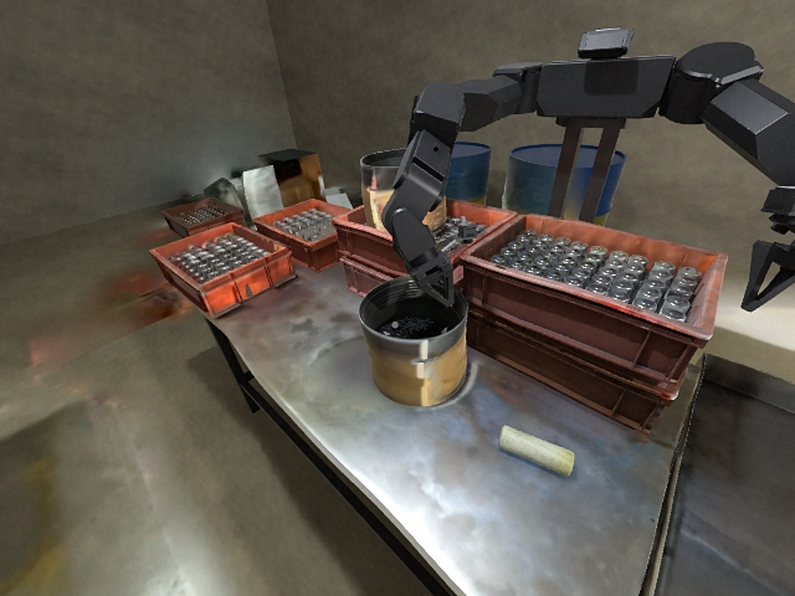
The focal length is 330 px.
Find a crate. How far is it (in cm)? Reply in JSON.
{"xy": [608, 394], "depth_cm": 60.6}
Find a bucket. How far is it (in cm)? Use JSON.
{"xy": [416, 376], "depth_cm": 62.3}
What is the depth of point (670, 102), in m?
0.724
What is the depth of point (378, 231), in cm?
81.3
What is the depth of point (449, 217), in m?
0.957
